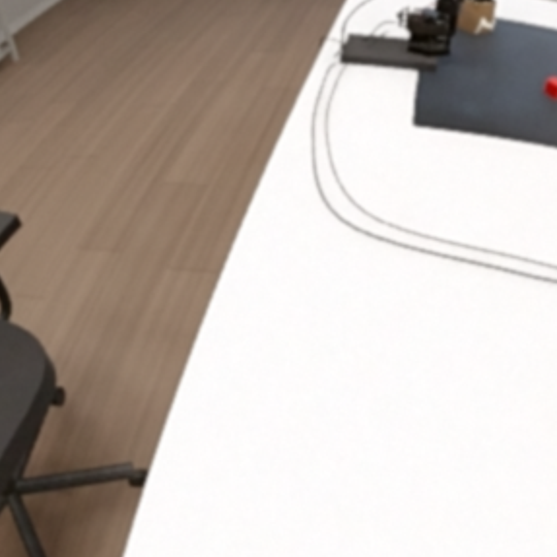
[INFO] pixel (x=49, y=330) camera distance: 1.64 m.
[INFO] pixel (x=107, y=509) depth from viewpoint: 1.23 m.
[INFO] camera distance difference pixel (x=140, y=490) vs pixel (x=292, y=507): 0.78 m.
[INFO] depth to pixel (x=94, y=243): 1.89 m.
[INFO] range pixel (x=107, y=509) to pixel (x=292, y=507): 0.93 m.
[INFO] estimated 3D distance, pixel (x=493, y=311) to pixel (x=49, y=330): 1.40 m.
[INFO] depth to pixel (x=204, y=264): 1.76 m.
